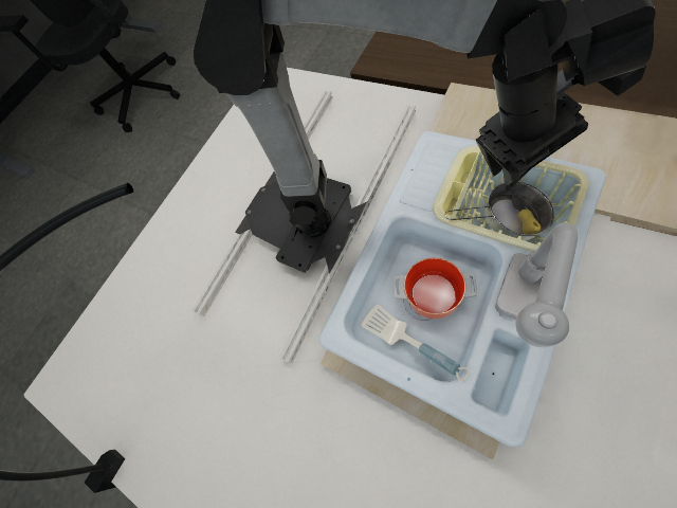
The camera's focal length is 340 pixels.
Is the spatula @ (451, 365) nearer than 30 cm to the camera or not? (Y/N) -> N
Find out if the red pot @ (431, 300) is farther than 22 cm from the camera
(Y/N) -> Y
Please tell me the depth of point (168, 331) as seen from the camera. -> Depth: 66.7 cm.
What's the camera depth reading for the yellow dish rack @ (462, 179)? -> I'd estimate 58.3 cm.
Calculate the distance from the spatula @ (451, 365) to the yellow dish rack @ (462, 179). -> ~31.9 cm
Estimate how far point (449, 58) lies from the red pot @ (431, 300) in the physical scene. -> I get 61.5 cm.
